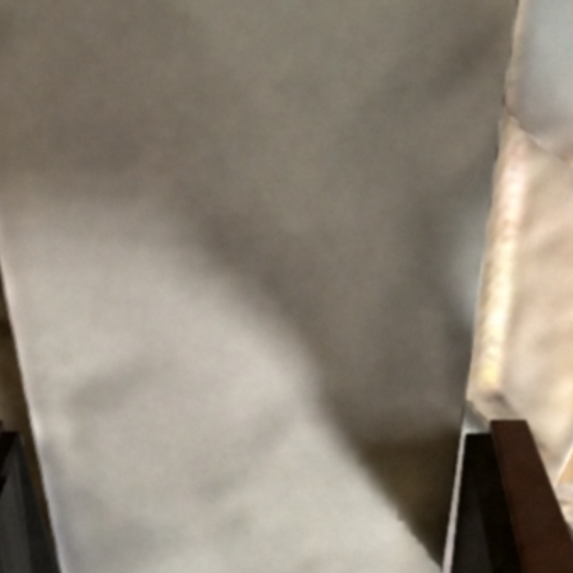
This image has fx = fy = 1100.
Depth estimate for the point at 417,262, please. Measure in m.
0.11 m
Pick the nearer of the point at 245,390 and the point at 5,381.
The point at 245,390
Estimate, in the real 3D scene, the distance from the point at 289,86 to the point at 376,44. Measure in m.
0.01 m
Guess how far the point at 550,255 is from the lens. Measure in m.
0.15 m
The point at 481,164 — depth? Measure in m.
0.11 m
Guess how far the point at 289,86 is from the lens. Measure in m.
0.10 m
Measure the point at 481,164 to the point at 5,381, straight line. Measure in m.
0.08 m
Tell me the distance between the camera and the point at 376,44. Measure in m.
0.10 m
